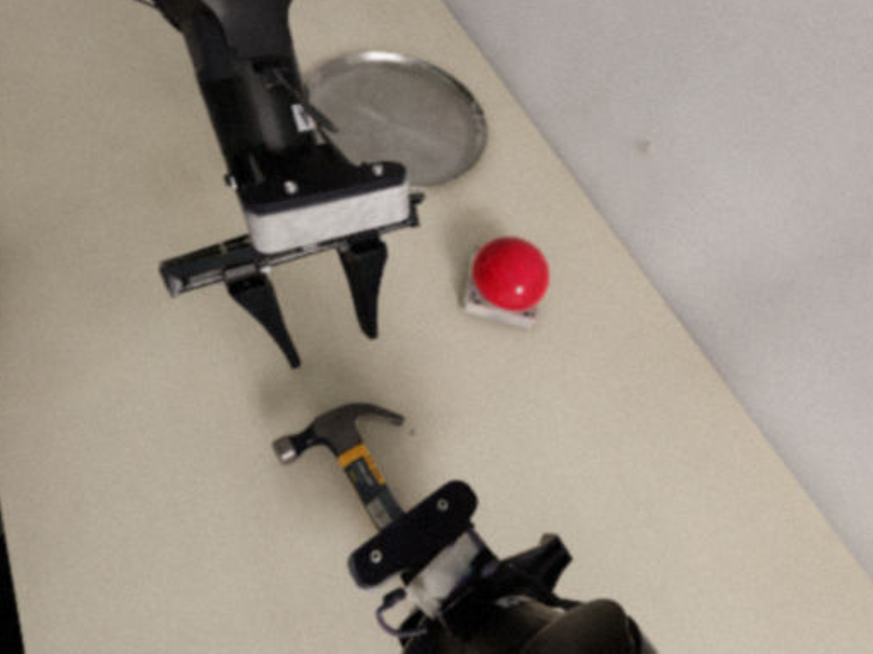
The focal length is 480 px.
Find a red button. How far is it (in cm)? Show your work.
Location: (518, 275)
Opposite edges: (497, 320), (518, 237)
Apparent span = sqrt((518 - 497)^2 + (320 - 237)^2) = 86 px
Physical span ≈ 9.8 cm
Depth = focal length * physical span / apparent span = 480 * 9.8 / 86 = 54.7 cm
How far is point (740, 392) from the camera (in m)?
0.581
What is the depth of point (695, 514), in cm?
50.8
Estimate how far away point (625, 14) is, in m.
0.540
